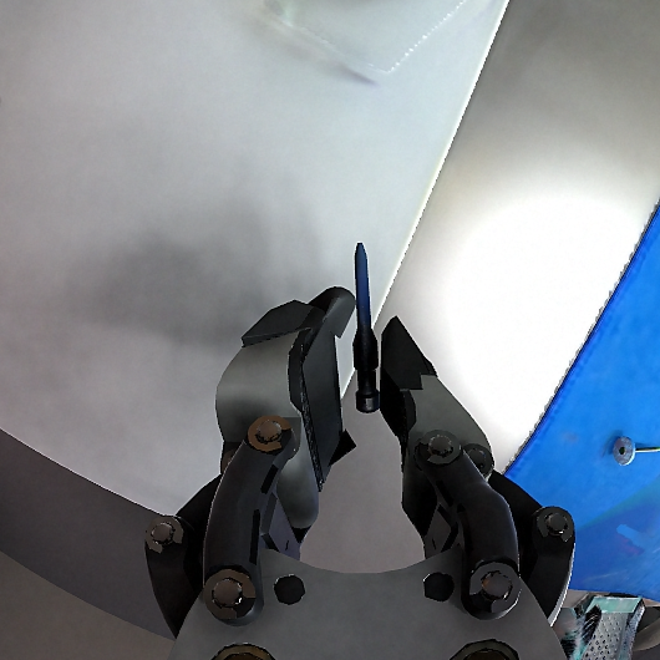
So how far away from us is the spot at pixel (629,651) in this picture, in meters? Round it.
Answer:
0.19 m.
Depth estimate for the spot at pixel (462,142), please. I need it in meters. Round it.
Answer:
0.14 m.
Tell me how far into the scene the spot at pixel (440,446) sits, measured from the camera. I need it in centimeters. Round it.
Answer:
8 cm.
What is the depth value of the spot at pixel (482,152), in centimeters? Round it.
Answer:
14 cm.
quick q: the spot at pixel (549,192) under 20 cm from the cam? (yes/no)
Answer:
Yes.
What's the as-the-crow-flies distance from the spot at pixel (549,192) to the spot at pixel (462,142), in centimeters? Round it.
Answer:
4 cm.
